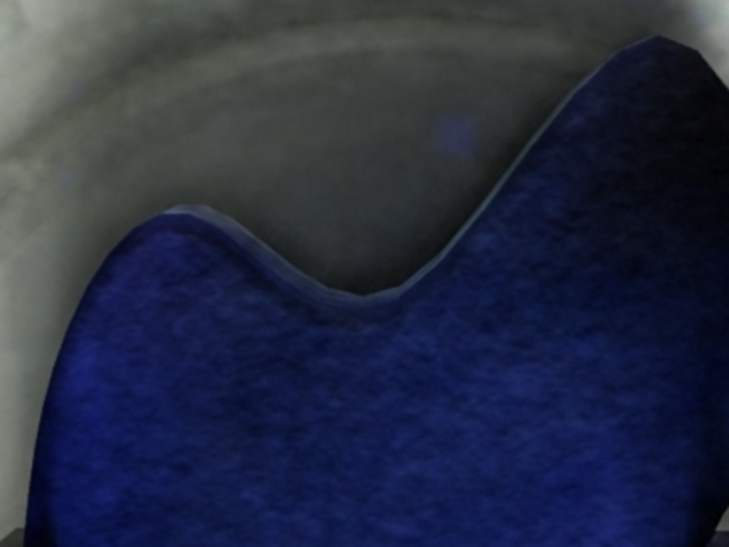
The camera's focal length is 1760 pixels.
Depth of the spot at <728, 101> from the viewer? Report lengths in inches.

6

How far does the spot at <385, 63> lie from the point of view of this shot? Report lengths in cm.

19

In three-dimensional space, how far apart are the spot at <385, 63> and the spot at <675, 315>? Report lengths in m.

0.04

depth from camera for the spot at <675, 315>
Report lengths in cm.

16

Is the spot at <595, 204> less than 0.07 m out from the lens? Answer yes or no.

no

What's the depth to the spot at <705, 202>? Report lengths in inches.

6

